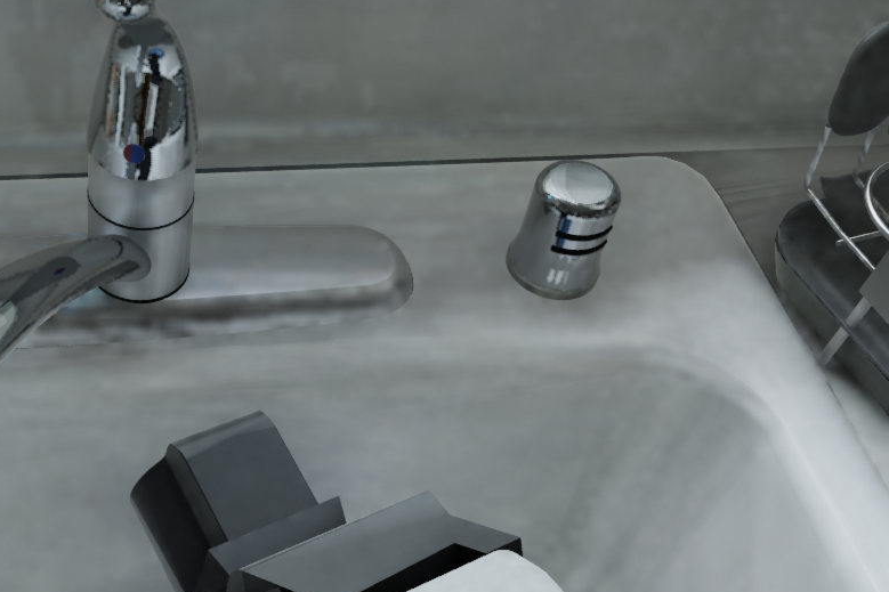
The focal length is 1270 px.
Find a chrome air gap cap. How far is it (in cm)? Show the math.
Pixel: (563, 257)
Edge pixels: (540, 296), (592, 164)
Size in the image = sqrt((592 - 540)^2 + (296 - 164)^2) = 142 px
Actual size: about 6.6 cm
Depth = focal length * actual size / size in the image = 1270 * 6.6 / 142 = 59.0 cm
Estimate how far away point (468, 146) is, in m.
0.688
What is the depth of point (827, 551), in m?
0.538
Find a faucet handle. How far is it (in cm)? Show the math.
Pixel: (124, 99)
Edge pixels: (97, 78), (192, 78)
Size in the image = 192 - 97 = 95 px
Actual size: about 3.7 cm
Depth = focal length * actual size / size in the image = 1270 * 3.7 / 95 = 49.5 cm
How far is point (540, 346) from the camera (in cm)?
59.1
